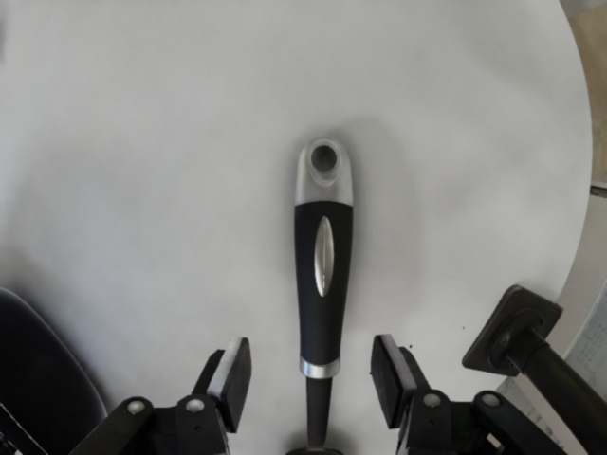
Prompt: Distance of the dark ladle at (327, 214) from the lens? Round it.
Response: About 0.13 meters

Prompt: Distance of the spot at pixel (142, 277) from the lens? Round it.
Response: About 0.16 meters

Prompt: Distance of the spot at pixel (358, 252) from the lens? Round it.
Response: About 0.15 meters

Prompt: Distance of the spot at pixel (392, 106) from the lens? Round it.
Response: About 0.13 meters

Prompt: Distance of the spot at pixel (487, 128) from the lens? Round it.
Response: About 0.13 meters

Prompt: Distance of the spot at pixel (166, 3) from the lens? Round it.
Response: About 0.12 meters

